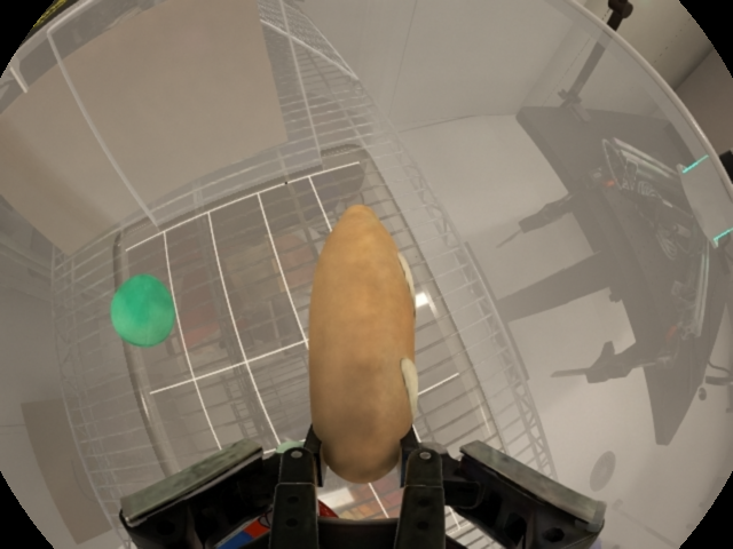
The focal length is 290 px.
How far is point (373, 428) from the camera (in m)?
0.10
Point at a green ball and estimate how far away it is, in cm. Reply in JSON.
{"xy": [155, 316], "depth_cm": 19.7}
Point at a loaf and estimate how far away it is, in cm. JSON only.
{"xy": [360, 273], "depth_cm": 11.5}
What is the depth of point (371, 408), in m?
0.10
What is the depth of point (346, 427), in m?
0.10
